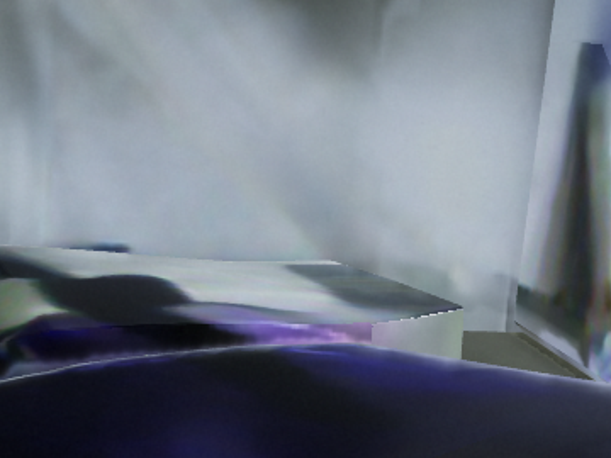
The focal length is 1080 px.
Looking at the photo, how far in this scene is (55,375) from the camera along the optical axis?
46.1 centimetres

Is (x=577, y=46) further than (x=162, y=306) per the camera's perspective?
Yes

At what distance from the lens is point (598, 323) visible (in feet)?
2.398

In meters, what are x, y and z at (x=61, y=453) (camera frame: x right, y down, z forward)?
(-0.092, 0.085, 0.407)

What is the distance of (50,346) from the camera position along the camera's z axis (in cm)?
48.8

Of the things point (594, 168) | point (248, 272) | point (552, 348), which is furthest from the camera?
point (552, 348)

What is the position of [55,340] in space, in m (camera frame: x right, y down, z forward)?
(-0.114, 0.051, 0.488)

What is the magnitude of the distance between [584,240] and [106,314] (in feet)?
1.231

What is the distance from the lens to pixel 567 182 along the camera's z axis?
783 mm

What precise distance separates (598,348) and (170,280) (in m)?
0.312

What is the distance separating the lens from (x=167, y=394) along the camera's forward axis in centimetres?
46.7

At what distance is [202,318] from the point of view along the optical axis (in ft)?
1.784

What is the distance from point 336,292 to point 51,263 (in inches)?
7.07

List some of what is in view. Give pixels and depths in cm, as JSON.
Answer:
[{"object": "purple bag", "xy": [347, 450], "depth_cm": 45.8}]

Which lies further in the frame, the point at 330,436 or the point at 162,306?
the point at 162,306

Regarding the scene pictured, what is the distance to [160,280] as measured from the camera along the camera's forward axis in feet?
1.889

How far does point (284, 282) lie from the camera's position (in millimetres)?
653

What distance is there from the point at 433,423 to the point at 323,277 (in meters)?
0.212
